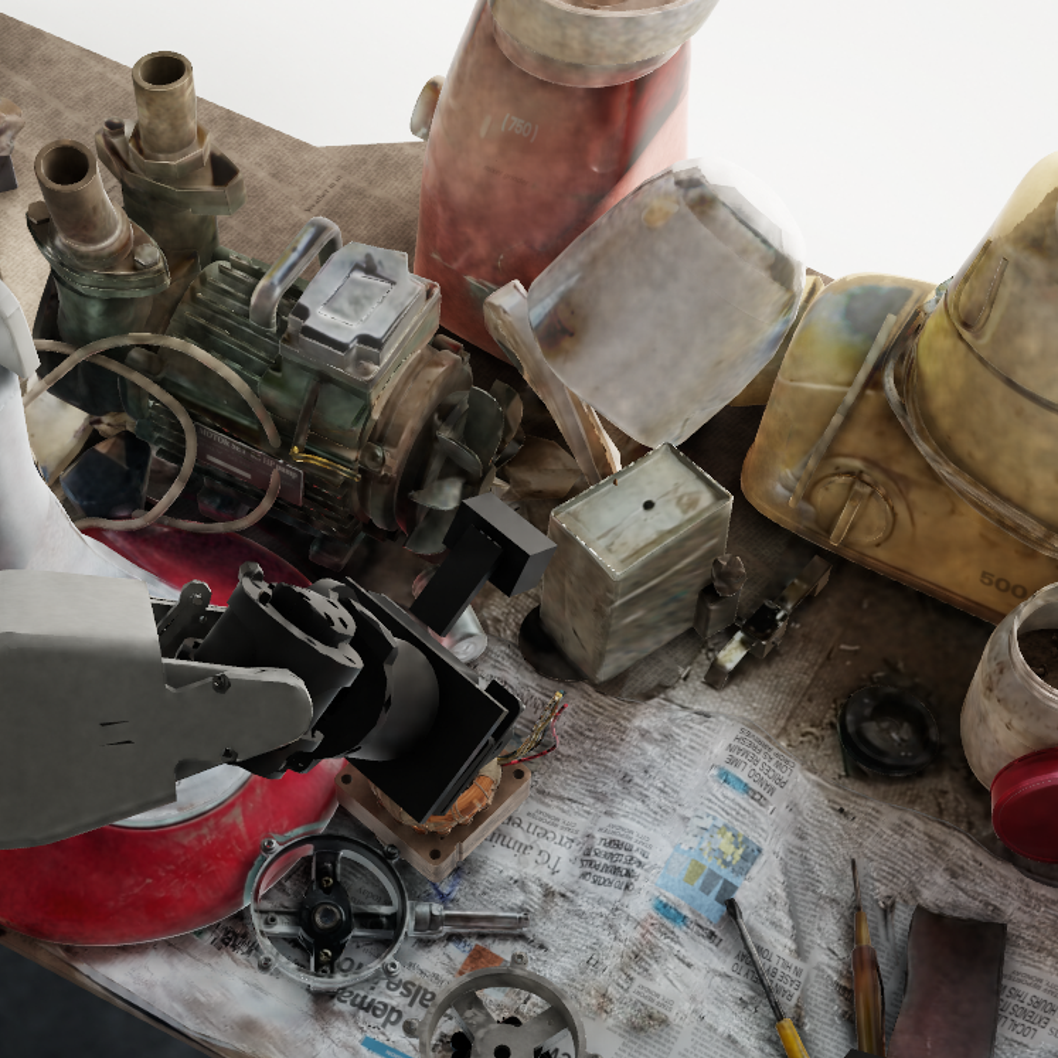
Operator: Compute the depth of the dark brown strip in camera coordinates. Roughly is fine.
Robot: Its depth is about 115 cm.
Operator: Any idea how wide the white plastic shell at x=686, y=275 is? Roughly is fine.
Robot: Approximately 16 cm.
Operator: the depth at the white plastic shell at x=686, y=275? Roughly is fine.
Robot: 116 cm, roughly.
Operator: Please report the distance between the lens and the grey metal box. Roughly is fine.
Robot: The camera is 119 cm from the grey metal box.
